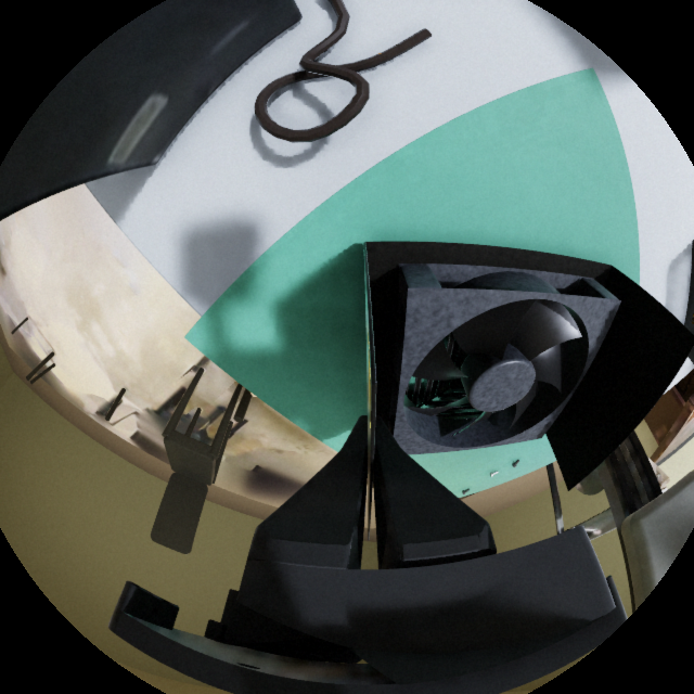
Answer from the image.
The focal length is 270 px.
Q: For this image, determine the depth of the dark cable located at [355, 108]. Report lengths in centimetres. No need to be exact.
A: 6cm.
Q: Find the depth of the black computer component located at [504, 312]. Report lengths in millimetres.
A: 107mm.
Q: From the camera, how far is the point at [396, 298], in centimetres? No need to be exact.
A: 13cm.
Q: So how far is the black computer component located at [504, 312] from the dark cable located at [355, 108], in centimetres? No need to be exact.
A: 10cm.
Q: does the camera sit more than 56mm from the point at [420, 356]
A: Yes.
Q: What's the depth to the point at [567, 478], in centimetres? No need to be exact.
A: 13cm.
